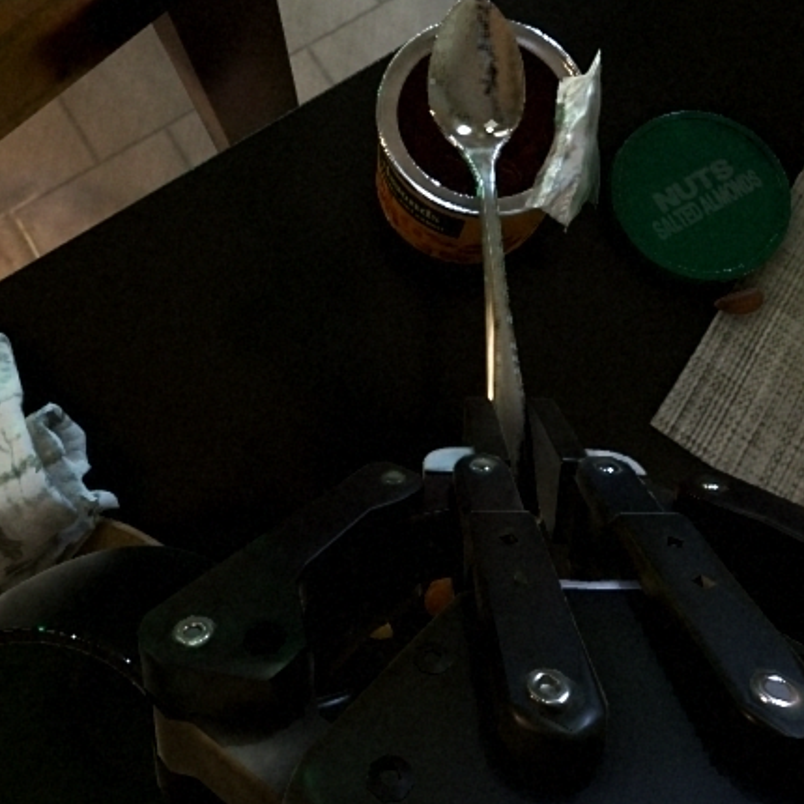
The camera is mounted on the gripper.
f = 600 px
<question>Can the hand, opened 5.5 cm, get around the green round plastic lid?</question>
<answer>Nope</answer>
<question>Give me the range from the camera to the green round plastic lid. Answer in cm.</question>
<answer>The depth is 28.8 cm.</answer>
